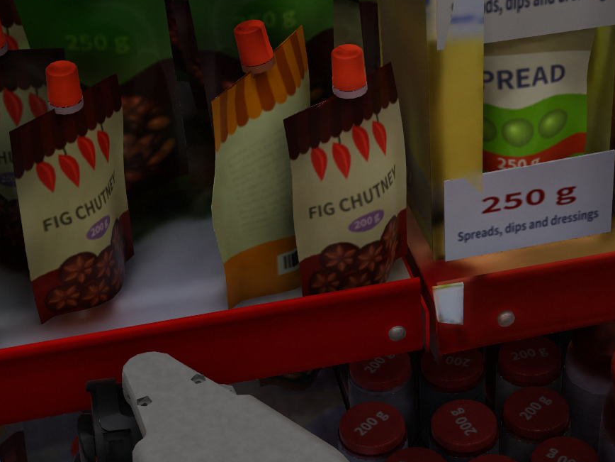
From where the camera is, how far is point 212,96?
2.670ft

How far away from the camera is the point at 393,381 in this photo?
3.562ft

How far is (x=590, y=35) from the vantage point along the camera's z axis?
0.714 m

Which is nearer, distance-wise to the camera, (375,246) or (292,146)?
(292,146)

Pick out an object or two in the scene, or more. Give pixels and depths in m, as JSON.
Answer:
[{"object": "fig chutney pouch", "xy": [68, 179], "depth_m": 0.706}]

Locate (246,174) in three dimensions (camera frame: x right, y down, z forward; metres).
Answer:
(-0.032, -0.030, 0.695)

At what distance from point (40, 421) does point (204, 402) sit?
646 millimetres

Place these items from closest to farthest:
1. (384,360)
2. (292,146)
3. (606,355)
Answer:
(292,146)
(606,355)
(384,360)

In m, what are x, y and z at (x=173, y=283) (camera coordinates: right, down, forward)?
(-0.078, 0.030, 0.765)

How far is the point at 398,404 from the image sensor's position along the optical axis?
1.100 meters

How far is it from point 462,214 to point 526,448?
1.113 ft

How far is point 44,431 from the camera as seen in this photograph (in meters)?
1.225

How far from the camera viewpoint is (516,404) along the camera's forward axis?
1.051m

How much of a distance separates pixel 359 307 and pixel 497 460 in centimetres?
32.3

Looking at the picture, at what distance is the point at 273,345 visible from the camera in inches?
28.95

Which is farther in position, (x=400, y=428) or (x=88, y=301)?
(x=400, y=428)

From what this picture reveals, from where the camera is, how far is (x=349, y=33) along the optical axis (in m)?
1.025

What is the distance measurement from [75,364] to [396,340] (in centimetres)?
18.0
